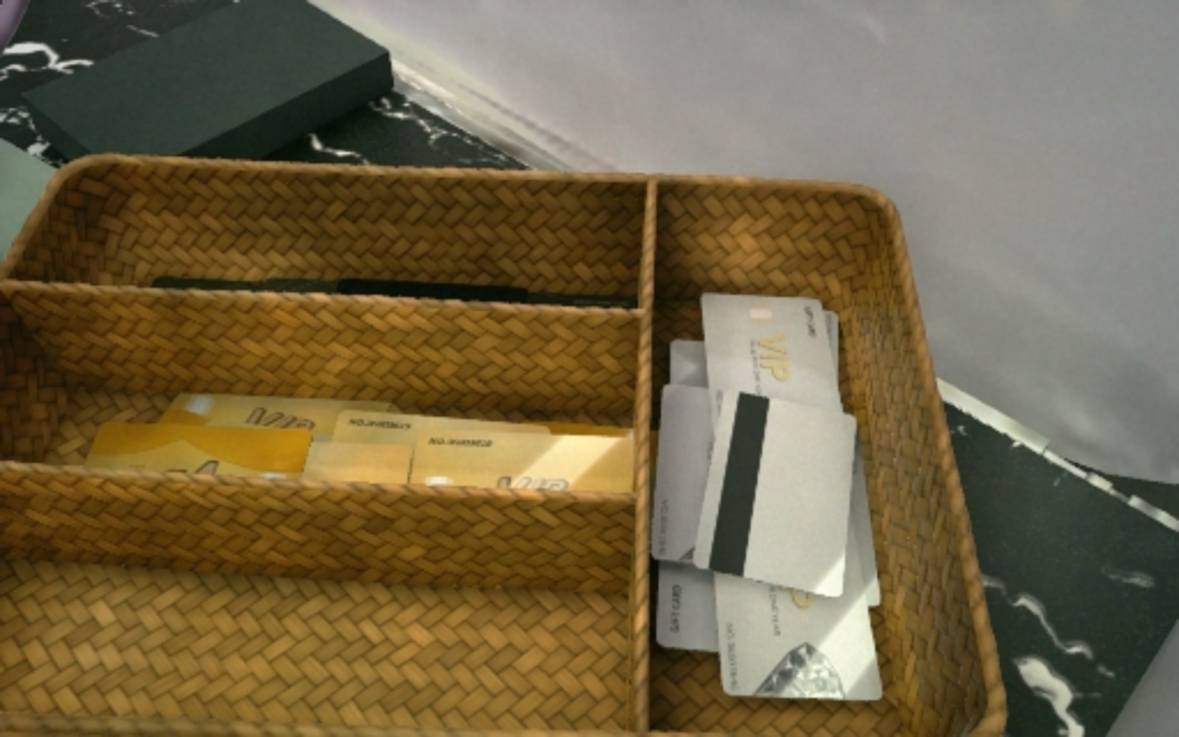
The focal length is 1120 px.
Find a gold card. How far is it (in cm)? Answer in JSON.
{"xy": [351, 424], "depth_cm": 44.8}
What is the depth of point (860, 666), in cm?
38.0
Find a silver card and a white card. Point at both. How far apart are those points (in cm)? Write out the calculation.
Silver card: pixel (675, 489), depth ≈ 42.4 cm
White card: pixel (790, 510), depth ≈ 41.8 cm
Difference in the image plane ≈ 4.3 cm
Depth difference = 42.4 − 41.8 = 0.6 cm
Distance = √(difference in the image plane² + depth difference²) = √(4.3² + 0.6²) = 4.3 cm
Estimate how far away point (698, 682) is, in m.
0.38
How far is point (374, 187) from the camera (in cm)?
47.7
